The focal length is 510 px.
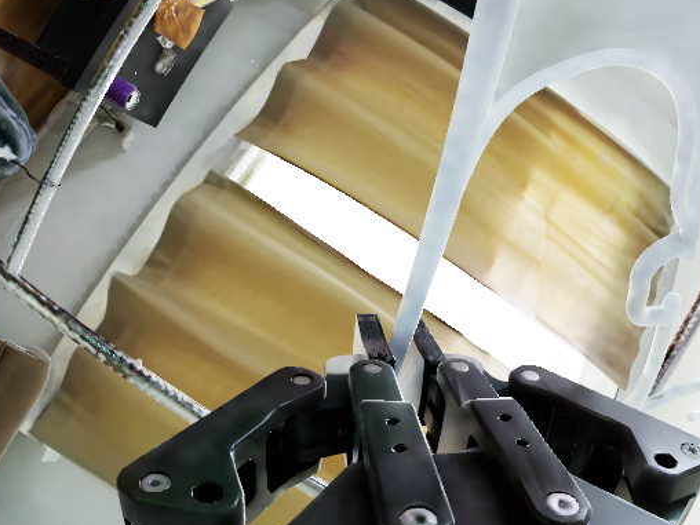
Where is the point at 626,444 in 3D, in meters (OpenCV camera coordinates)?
(0.065, 0.041, 0.101)

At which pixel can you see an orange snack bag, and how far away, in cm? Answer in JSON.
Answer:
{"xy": [181, 22], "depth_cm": 118.7}

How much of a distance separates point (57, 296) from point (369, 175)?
1.118m

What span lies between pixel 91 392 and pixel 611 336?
174.0cm

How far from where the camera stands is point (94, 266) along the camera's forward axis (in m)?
1.533

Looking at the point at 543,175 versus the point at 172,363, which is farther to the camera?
the point at 543,175

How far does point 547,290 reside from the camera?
166.5 centimetres

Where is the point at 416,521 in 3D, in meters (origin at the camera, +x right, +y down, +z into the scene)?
(0.011, 0.040, 0.071)

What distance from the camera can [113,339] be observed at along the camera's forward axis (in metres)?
1.369

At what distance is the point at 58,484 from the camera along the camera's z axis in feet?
4.289

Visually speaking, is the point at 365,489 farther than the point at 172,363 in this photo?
No

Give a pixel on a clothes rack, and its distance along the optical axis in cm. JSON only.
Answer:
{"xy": [19, 291], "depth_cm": 54.7}

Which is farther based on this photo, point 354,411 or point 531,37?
point 354,411

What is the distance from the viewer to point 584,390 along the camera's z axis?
0.391ft

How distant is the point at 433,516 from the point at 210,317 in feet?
4.720

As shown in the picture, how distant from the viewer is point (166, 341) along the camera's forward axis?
1332mm

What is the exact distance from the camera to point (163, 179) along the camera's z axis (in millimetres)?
1666

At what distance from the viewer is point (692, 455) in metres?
0.091

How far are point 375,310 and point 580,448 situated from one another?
1.362 m
